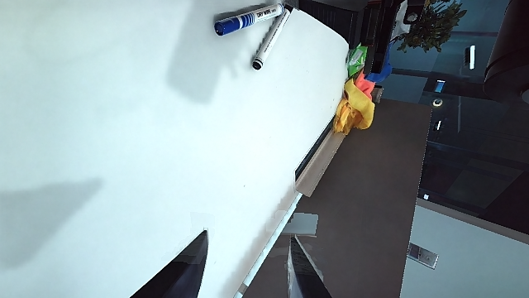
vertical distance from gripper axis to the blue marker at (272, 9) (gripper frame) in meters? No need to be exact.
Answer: up 0.14m
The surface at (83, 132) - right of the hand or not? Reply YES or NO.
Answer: NO
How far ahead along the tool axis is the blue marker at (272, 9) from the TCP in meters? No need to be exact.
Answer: 0.28m
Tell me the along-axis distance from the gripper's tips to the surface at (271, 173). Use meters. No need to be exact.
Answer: 0.36m
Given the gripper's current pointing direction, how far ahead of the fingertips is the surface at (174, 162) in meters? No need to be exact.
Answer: 0.15m
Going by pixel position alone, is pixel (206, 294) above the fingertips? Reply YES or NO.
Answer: NO
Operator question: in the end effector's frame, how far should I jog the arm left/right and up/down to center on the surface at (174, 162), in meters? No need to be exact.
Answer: left 0.11m / down 0.04m
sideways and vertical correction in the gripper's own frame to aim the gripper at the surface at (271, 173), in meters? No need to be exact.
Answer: right 0.01m / down 0.18m
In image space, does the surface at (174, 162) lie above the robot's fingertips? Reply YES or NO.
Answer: YES
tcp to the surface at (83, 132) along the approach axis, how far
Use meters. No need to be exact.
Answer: 0.08m
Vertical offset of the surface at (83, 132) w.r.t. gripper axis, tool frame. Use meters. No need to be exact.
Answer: up 0.02m
